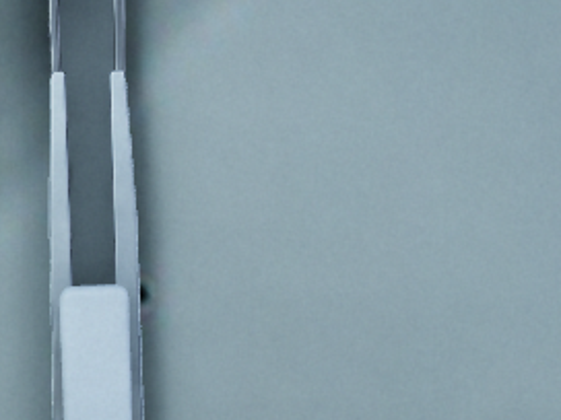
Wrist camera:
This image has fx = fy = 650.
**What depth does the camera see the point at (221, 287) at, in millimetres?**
146mm

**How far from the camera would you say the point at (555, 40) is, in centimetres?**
17cm

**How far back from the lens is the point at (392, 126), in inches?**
6in

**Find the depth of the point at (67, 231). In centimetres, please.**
13cm

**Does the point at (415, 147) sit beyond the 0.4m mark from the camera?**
nope

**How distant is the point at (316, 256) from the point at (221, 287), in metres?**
0.02m

